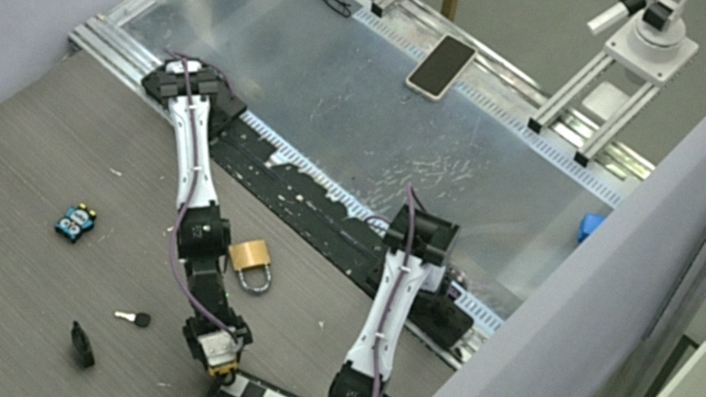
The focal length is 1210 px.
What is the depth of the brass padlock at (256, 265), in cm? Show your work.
Real size ≈ 6.5 cm
Opposite edges: (235, 272), (270, 262)
Size in the image = √((270 − 235)² + (272 − 262)²) = 36 px
Distance = focal length × real size / size in the image = 1210 × 6.5 / 36 = 218.5 cm
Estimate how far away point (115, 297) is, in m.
2.146
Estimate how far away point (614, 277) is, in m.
1.460
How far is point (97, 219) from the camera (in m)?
2.244
